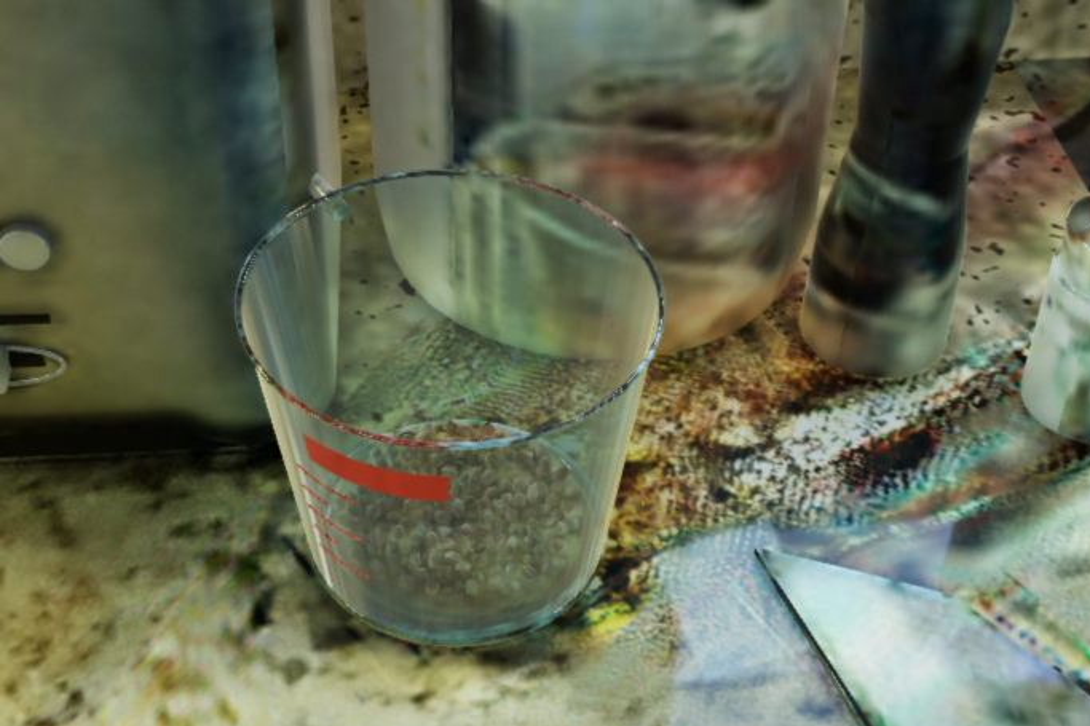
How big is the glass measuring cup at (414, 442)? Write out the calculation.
Actual size ≈ 14.2 cm
Edge pixels: (367, 623), (486, 169)
Size in pixels = √((486 − 367)² + (623 − 169)²) = 469 px
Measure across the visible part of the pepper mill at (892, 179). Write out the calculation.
Actual size ≈ 4.3 cm
Edge pixels: (839, 168), (966, 194)
Size in pixels = √((966 − 839)² + (194 − 168)²) = 130 px
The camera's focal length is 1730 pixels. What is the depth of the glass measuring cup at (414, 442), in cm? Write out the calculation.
Depth = focal length × actual size ÷ size in pixels = 1730 × 14.2 ÷ 469 = 52.4 cm
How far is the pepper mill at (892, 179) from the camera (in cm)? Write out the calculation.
Depth = focal length × actual size ÷ size in pixels = 1730 × 4.3 ÷ 130 = 57.2 cm
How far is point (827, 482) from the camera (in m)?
0.578
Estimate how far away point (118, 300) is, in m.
0.523
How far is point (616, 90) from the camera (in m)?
0.536
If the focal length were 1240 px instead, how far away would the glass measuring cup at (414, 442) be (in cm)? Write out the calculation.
Depth = focal length × actual size ÷ size in pixels = 1240 × 14.2 ÷ 469 = 37.5 cm
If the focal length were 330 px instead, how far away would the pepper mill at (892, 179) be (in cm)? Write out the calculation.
Depth = focal length × actual size ÷ size in pixels = 330 × 4.3 ÷ 130 = 10.9 cm
